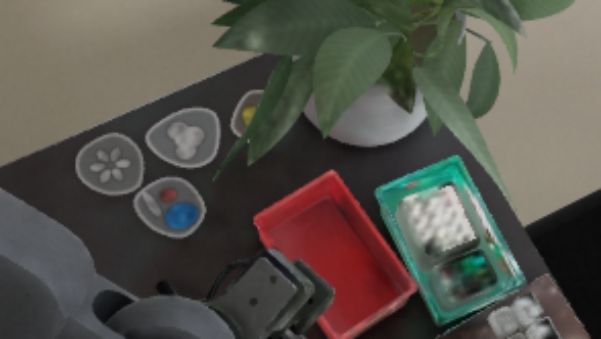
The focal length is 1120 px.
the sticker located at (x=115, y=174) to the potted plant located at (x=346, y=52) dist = 0.387 metres.
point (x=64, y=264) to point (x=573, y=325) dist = 0.564 metres.
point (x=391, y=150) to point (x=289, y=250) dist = 0.151 metres.
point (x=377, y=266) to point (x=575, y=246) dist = 0.380 metres.
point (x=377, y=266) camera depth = 1.100 metres.
